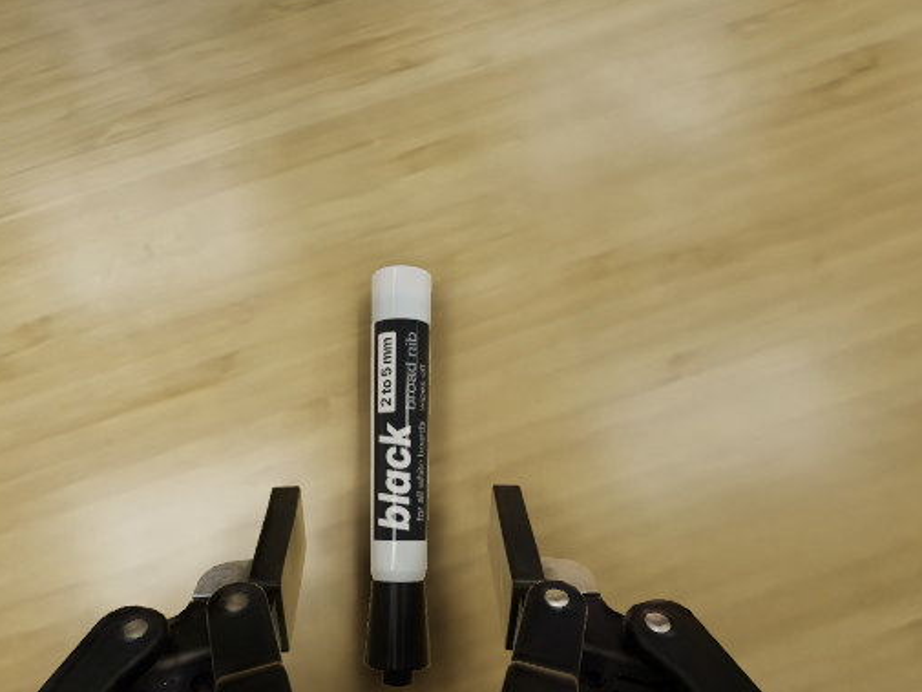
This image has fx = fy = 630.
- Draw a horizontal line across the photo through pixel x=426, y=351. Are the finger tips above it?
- No.
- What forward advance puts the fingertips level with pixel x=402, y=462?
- Roughly 1.2 cm ahead of the tips.
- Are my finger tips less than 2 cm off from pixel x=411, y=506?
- Yes
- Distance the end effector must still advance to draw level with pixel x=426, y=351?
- 3.6 cm.
